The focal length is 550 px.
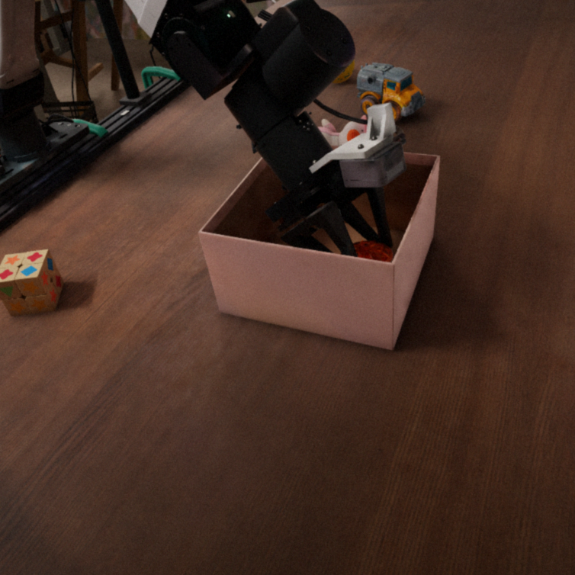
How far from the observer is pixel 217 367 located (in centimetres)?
52.3

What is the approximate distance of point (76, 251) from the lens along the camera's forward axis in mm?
693

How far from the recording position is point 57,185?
2.712 ft

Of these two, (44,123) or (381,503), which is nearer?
(381,503)

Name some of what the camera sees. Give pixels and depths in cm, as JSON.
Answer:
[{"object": "wooden puzzle cube", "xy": [33, 291], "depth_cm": 58.9}]

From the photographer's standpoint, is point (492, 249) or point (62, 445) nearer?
point (62, 445)

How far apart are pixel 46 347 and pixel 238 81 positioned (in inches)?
12.90

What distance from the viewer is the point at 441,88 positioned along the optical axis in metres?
0.942

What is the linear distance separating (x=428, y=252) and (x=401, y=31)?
760mm

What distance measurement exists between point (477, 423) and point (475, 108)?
59.2 centimetres

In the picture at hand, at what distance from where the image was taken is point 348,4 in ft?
4.495

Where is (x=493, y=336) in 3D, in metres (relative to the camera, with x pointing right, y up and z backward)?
(0.192, -0.046, -0.515)

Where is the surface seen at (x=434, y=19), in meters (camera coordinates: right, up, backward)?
(0.322, 0.589, -1.217)

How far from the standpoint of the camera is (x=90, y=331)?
0.580 meters

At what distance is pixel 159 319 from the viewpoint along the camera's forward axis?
22.90 inches

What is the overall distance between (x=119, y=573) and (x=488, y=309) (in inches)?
15.43

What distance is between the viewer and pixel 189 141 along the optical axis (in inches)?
35.11

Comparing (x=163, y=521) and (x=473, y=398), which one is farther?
(x=473, y=398)
